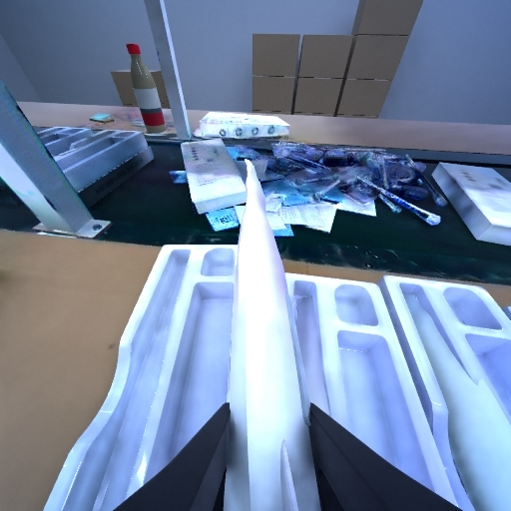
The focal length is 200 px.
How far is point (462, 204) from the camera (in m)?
0.377
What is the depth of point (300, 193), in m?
0.415
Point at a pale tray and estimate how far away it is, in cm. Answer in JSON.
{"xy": [86, 160], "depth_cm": 36.6}
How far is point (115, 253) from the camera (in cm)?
28.0
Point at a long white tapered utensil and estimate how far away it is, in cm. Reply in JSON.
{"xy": [275, 471], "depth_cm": 4.3}
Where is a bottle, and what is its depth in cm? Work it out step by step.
Location: (145, 84)
Edges: (133, 91), (155, 85)
Span in the image = sqrt((155 - 133)**2 + (91 - 85)**2) = 23 px
True span ~ 6.7 cm
Distance from the camera = focal length * true span / span in the image = 200 * 6.7 / 23 = 58.3 cm
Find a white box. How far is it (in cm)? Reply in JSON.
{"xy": [479, 184], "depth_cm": 40.3}
